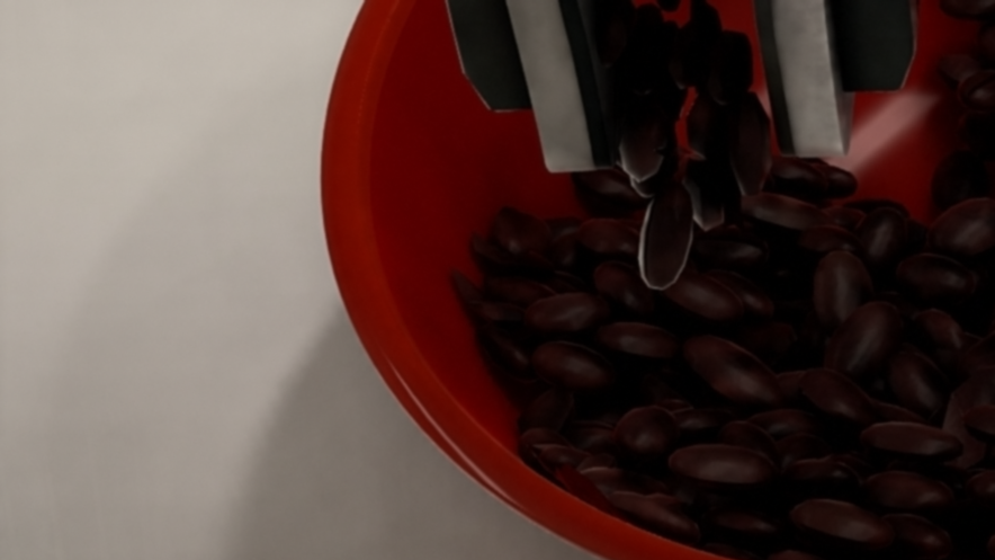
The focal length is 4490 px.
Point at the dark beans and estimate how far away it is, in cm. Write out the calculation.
Location: (690, 56)
Opposite edges: (620, 147), (769, 120)
Size in pixels = sqrt((769 - 620)**2 + (147 - 120)**2) = 151 px
Physical size ~ 1.5 cm
Distance from the camera = focal length * physical size / size in pixels = 4490 * 1.5 / 151 = 44.6 cm
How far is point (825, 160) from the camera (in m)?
0.596
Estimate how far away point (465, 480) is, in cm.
58.2
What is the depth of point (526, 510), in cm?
50.1
